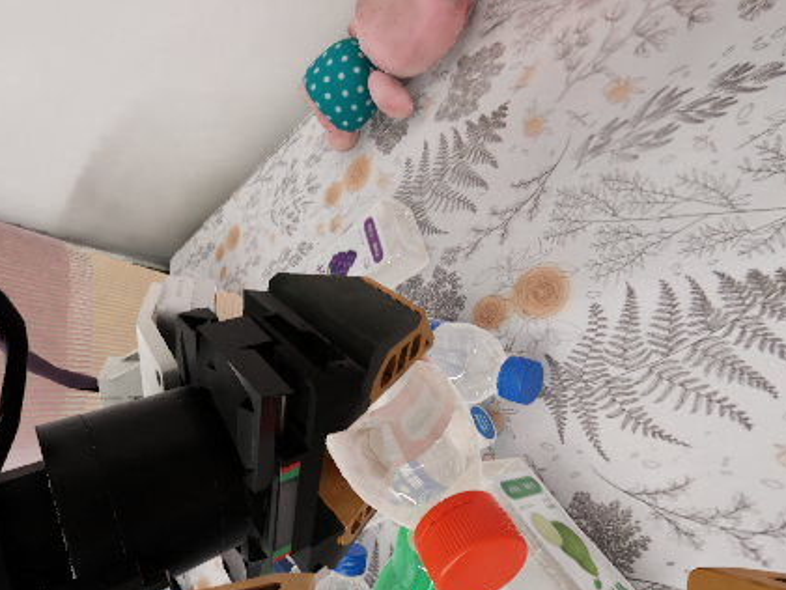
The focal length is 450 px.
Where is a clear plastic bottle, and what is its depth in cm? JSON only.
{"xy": [394, 463], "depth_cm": 15.0}
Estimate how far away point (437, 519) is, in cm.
13.3
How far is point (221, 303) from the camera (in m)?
0.58
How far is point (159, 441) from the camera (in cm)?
12.6
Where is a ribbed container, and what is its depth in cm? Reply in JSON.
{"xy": [10, 266], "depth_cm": 41.2}
